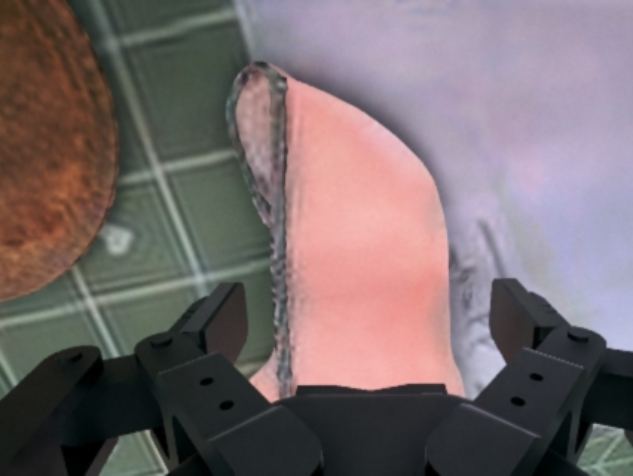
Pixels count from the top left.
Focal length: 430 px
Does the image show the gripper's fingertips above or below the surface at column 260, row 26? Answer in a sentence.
In the image, the gripper's fingertips are below the surface at column 260, row 26.
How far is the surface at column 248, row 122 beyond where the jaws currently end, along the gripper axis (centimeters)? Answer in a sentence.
Ignoring sideways offset, the surface at column 248, row 122 is ahead of the fingertips along the gripper's pointing direction by 2.5 centimeters.
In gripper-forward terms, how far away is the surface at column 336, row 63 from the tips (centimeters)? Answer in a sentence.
The remaining forward travel before the fingers are even with the surface at column 336, row 63 is 3.2 centimeters.
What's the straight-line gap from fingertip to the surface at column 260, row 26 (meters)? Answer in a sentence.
Right now, the surface at column 260, row 26 is 0.108 meters from the gripper tips.
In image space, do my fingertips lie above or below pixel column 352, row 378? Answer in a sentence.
The fingertips appear above pixel column 352, row 378 in the image.
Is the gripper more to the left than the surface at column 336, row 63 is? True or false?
False
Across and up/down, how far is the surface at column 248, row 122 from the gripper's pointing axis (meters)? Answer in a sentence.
To center the surface at column 248, row 122 on the tool axis, the gripper moves 0.045 meters to the left and 0.061 meters up.
